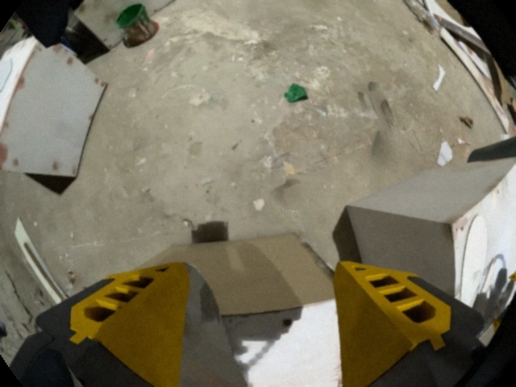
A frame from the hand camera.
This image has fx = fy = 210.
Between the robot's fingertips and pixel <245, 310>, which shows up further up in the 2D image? The robot's fingertips are further up in the 2D image.
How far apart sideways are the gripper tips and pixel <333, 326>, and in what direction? 72 millimetres right.
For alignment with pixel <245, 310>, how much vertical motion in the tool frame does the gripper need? Target offset 98 millimetres down.
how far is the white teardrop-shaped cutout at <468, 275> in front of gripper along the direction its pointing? Close to 37 millimetres.
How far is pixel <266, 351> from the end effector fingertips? Close to 144 millimetres.
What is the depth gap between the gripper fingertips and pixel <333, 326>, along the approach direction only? Something like 33 millimetres.
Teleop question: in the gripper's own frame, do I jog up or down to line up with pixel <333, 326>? Shift down.
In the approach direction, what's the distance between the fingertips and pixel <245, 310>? 44 millimetres.
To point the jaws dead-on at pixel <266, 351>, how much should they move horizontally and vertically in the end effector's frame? Shift 7 millimetres right and 143 millimetres down.
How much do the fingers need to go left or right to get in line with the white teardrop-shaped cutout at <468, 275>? Around 266 millimetres right.
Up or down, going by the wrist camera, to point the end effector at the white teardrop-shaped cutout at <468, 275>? Move down in the image.
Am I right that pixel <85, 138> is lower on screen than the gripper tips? No.
